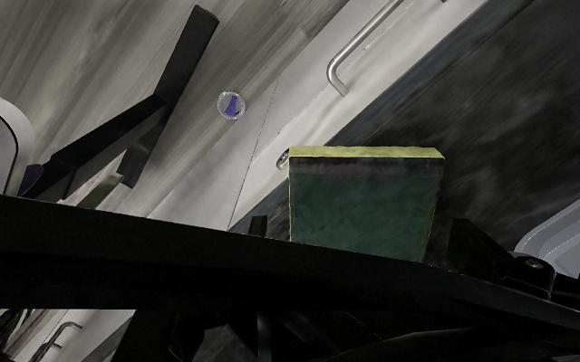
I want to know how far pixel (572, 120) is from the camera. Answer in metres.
0.167
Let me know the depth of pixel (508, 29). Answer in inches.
5.8
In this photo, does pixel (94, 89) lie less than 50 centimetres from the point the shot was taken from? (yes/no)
No
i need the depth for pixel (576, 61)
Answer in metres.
0.153
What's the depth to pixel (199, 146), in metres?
1.135
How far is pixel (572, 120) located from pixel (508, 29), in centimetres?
6.1
